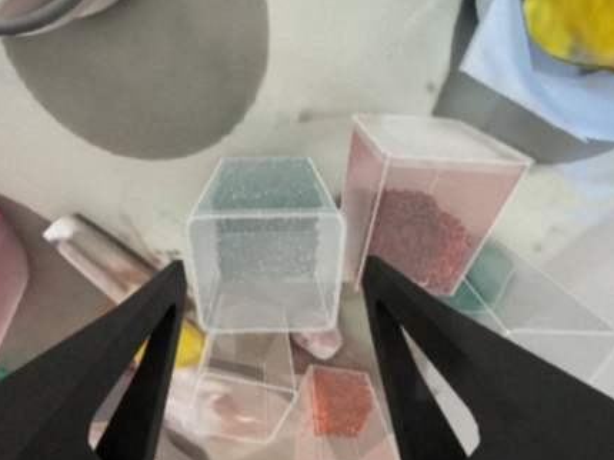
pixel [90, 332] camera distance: 7 cm
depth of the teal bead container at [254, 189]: 12 cm
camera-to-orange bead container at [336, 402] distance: 22 cm
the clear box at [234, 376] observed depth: 15 cm
